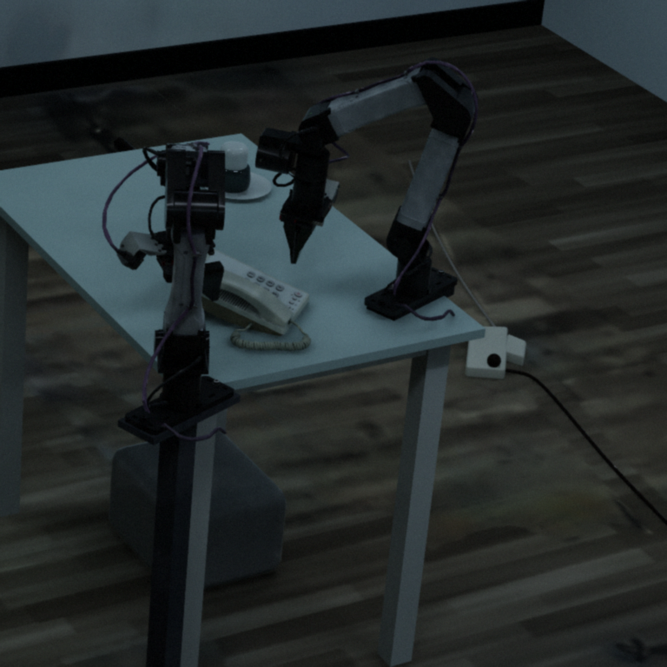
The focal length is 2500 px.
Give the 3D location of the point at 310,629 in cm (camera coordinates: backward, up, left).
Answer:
(-489.1, -57.9, 4.5)

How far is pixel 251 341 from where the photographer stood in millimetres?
4339

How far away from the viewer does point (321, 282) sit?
456.4 cm

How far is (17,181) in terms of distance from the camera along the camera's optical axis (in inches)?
190.28

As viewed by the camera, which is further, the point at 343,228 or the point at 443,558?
the point at 443,558

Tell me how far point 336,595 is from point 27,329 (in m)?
1.251

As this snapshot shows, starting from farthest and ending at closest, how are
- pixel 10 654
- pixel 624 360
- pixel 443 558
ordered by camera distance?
1. pixel 624 360
2. pixel 443 558
3. pixel 10 654

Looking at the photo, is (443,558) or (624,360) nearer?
(443,558)

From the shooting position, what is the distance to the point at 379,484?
5.396 m

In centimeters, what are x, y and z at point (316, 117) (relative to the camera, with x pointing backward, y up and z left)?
(-437.4, 37.8, 3.0)

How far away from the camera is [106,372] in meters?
5.725

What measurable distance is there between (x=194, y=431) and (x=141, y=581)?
949mm

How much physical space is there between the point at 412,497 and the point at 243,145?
0.774 metres

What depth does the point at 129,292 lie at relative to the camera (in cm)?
446.3

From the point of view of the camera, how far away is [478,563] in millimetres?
5154

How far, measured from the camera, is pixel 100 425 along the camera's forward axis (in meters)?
5.512

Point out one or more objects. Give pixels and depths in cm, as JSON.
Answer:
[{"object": "white dish", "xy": [258, 186], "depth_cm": 490.3}, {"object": "telephone handset", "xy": [236, 285], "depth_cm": 434.9}, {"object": "telephone cord", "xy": [282, 345], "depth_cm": 431.2}]

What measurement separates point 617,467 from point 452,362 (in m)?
0.556
